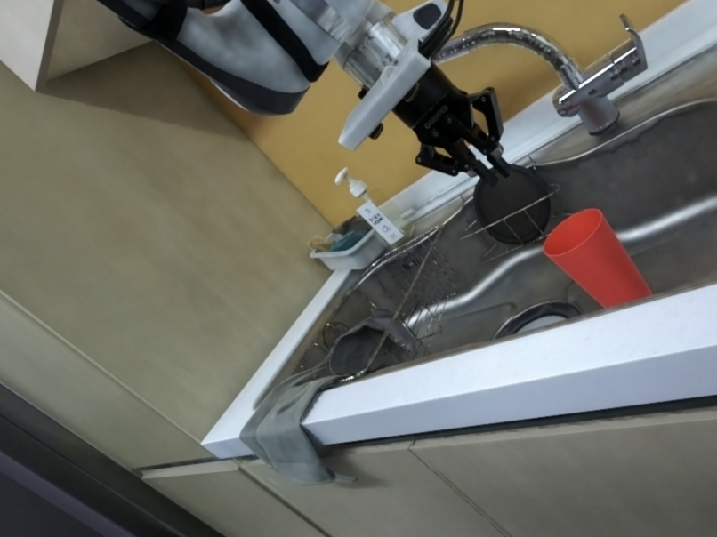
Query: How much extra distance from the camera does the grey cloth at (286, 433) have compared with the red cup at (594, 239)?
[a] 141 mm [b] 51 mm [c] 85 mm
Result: a
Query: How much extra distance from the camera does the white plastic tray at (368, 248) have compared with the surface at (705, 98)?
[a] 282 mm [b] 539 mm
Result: b
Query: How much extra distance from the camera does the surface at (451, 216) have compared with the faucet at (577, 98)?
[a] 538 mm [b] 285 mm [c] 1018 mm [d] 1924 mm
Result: b
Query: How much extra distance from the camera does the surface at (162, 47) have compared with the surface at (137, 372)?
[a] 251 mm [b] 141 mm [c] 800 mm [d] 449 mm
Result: a
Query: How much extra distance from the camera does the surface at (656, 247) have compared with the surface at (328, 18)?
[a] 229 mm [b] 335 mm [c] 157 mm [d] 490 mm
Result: a
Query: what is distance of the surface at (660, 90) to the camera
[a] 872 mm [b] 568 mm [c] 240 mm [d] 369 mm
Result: b
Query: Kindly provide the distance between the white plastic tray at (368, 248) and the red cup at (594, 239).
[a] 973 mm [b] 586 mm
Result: b
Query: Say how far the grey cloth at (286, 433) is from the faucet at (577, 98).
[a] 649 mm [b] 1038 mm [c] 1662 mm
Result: a
